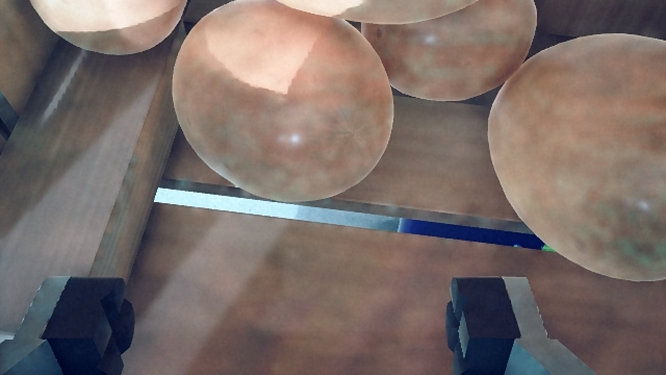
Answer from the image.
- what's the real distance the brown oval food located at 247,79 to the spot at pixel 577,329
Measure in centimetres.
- 11.7 cm.
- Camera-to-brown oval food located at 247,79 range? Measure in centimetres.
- 13.7 cm.
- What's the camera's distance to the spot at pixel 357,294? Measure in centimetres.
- 17.6 cm.
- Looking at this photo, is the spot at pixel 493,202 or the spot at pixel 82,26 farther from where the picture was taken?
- The spot at pixel 493,202.
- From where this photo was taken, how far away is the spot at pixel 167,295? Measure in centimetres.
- 17.5 cm.
